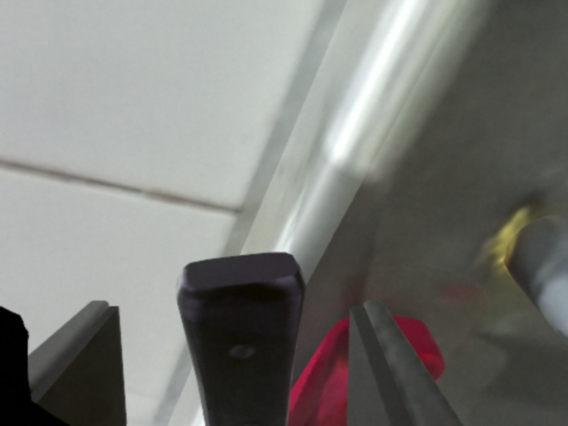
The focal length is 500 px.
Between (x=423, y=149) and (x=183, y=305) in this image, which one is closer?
(x=183, y=305)

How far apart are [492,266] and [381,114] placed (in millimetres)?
75

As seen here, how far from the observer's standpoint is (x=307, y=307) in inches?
6.51

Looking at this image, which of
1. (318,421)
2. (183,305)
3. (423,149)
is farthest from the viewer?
(318,421)

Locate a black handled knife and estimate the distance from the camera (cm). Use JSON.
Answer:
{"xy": [229, 345], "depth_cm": 11.9}

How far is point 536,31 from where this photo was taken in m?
0.12

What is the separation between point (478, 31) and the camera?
119 millimetres

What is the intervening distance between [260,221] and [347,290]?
0.04 m

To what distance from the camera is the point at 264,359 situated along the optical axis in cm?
12.5

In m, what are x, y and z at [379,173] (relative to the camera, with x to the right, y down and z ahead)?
(0.026, -0.011, 0.138)

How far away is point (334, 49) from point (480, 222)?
70 mm

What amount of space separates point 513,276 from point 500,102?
0.06m

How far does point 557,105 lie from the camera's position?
136mm

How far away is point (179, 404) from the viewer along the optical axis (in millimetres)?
241

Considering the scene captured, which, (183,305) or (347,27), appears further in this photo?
(347,27)

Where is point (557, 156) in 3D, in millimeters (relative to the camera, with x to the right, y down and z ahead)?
(79, -16, 146)

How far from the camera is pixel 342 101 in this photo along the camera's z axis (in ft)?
0.46

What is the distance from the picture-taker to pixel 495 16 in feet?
0.39
